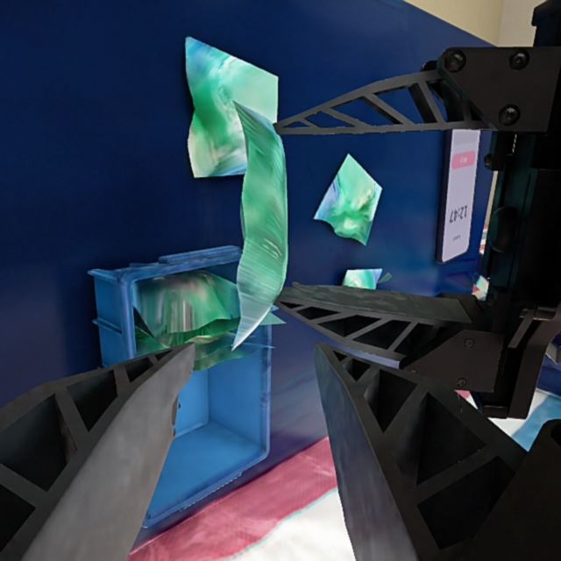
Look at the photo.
Is the camera closer to the green bag located at x=262, y=199 than to the phone located at x=449, y=237? Return a boolean. Answer: True
Is the camera closer to point x=334, y=23 than to point x=544, y=343? Return a boolean. Answer: False
Is the camera closer to point x=170, y=163 than to point x=302, y=406? Return a boolean. Answer: True
Is the camera closer to point x=343, y=519 than to point x=109, y=498? Return a boolean. Answer: False
Depth of point x=361, y=329 from the viewer (mm)? Answer: 169 millimeters.
How far apart, point to point, are point x=544, y=343 and point x=361, y=329 (mm)? Answer: 62 millimeters.
